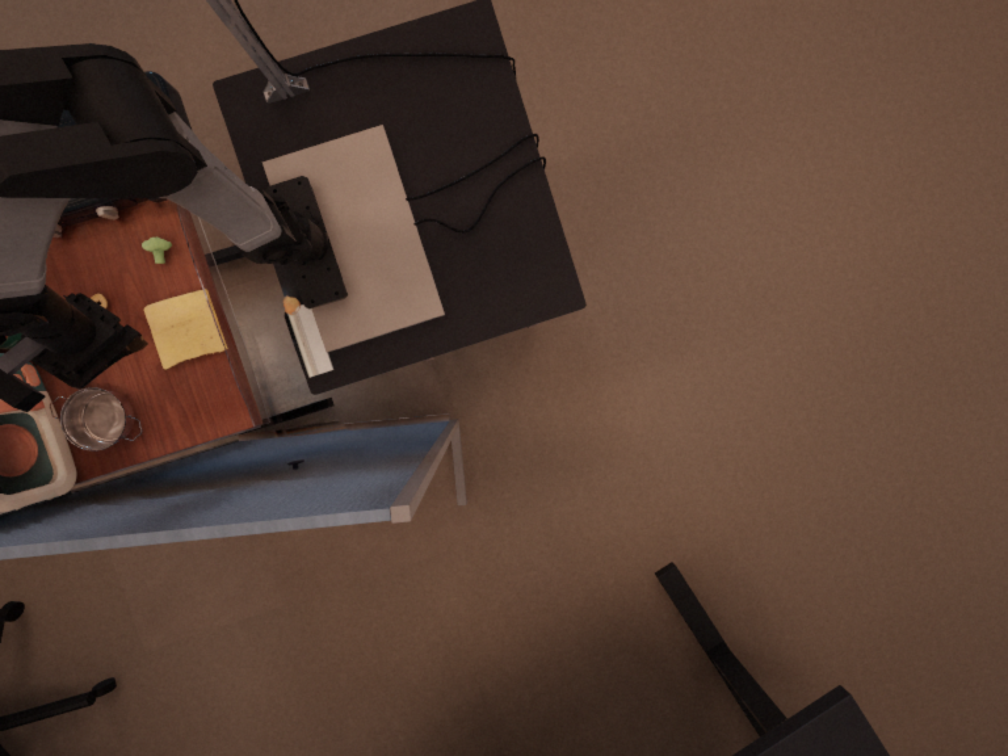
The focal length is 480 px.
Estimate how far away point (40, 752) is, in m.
1.503
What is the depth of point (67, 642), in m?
1.494
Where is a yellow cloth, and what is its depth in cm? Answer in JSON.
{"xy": [171, 318], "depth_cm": 76.0}
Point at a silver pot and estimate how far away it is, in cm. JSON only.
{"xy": [114, 419], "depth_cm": 77.1}
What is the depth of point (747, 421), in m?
1.535
